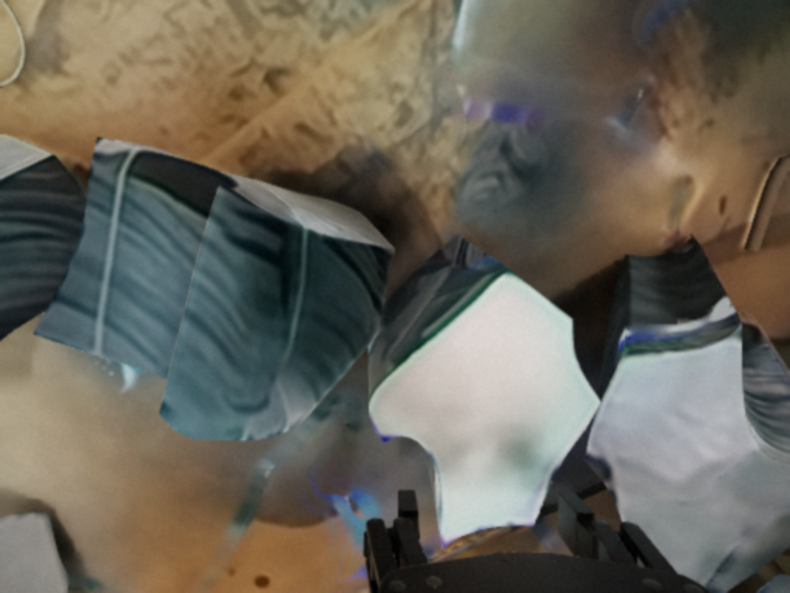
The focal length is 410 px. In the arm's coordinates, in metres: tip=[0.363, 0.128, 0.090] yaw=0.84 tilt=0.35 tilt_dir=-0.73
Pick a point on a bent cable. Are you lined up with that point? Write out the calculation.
Bent cable: pixel (762, 216)
Going straight down, the gripper lands at: (474, 466)
Error right in the image ≈ 0.188 m
Error up in the image ≈ 0.117 m
Image right, in the arm's axes = (cos(yaw), sin(yaw)) = (cos(0.84), sin(0.84)) = (0.667, 0.745)
Image up, in the arm's axes = (-sin(yaw), cos(yaw)) = (-0.745, 0.667)
Move = error right × image right + error up × image up = 0.188 × (0.667, 0.745) + 0.117 × (-0.745, 0.667) = (0.038, 0.218) m
Goal = tip + move = (0.363, 0.128) + (0.038, 0.218) = (0.401, 0.346) m
Distance to move = √(0.038² + 0.218²) = 0.221 m
Lined up (within 0.02 m)? 0.221 ≥ 0.02, so no
